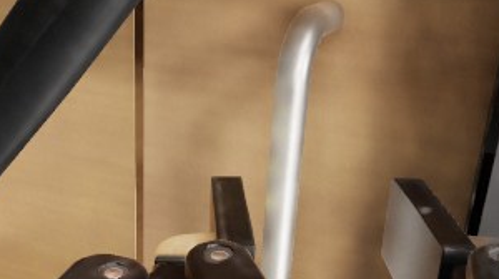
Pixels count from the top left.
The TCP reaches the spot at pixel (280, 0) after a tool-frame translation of 1 millimetre left, 40 millimetres up and 71 millimetres forward.
